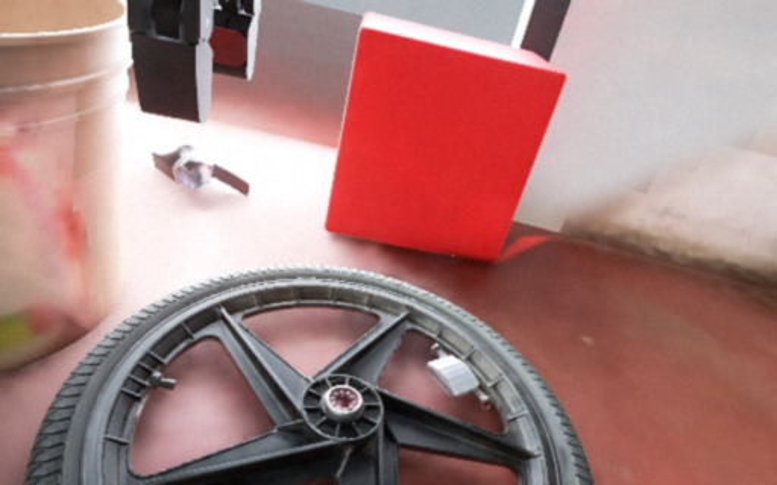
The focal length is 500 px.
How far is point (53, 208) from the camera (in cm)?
45.2
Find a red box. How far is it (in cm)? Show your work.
Location: (457, 109)
Edge pixels: (414, 248), (466, 36)
Apparent size = sqrt((466 - 414)**2 + (248 - 36)**2) = 218 px
Actual size ~ 34.8 cm
Distance from the camera = focal length * actual size / apparent size = 500 * 34.8 / 218 = 79.8 cm
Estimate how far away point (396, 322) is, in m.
0.610
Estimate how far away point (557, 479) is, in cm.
45.8
